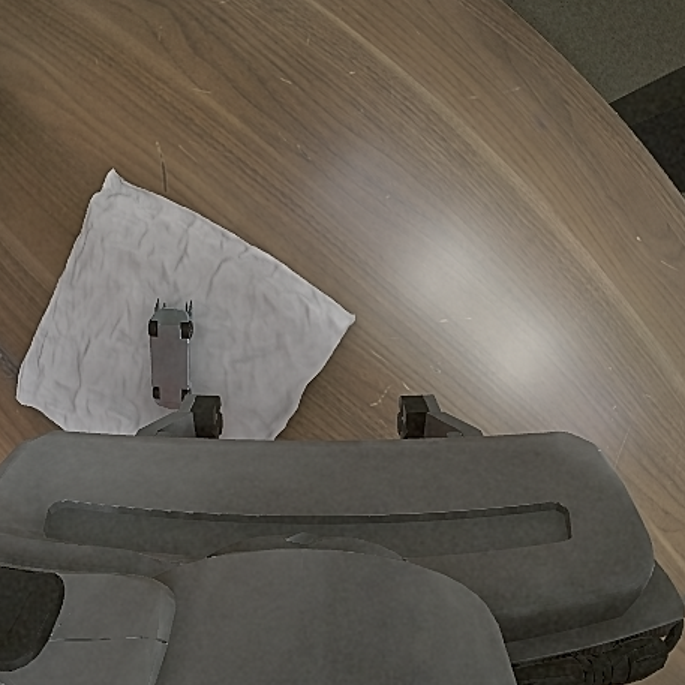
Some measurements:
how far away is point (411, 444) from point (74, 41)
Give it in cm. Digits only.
38

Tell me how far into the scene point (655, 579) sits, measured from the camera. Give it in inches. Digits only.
4

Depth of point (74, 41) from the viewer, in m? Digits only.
0.29

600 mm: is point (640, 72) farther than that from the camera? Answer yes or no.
yes

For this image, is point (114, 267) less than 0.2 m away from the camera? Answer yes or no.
no

